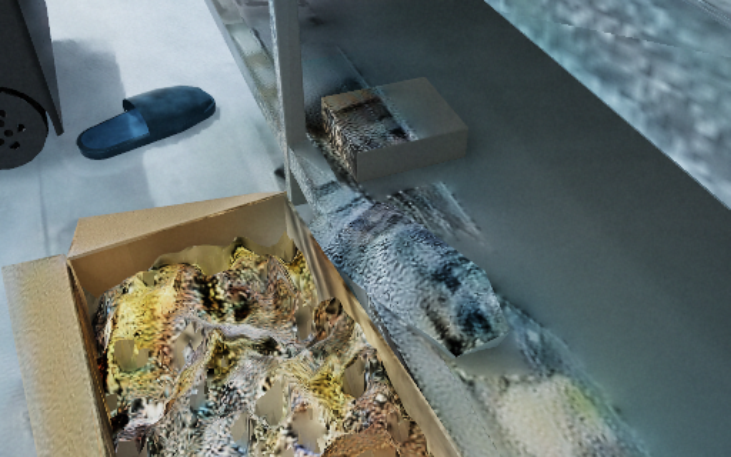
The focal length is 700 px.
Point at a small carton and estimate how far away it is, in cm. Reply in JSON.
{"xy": [394, 110], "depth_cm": 94.9}
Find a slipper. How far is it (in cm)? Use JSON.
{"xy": [146, 119], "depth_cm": 115.1}
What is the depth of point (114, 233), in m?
0.804
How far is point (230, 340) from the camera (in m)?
0.708
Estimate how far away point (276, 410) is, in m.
0.650
